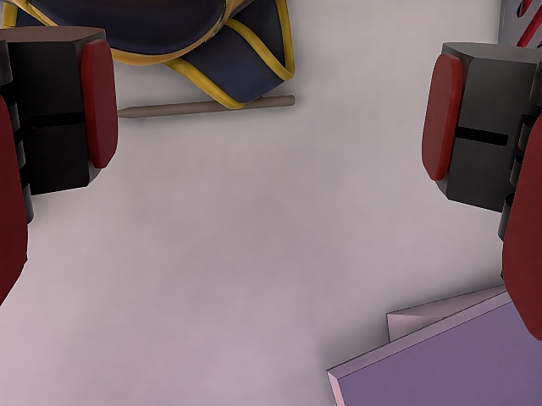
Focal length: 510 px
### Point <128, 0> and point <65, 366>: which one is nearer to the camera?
point <128, 0>

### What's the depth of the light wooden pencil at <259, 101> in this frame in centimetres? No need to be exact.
34

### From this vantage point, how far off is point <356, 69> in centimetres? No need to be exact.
37

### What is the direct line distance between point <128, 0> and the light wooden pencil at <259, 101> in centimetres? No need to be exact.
12

